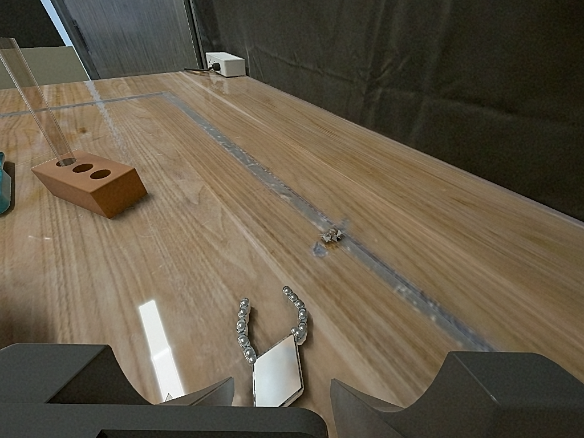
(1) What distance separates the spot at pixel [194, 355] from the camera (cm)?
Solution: 16.1 cm.
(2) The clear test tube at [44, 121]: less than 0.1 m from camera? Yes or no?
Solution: No.
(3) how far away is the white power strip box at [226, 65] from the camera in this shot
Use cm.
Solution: 68.8 cm.
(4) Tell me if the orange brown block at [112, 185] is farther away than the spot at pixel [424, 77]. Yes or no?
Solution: No.
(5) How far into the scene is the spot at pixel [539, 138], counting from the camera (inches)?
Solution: 11.5 in.
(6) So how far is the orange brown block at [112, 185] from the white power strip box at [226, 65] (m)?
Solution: 0.618 m.
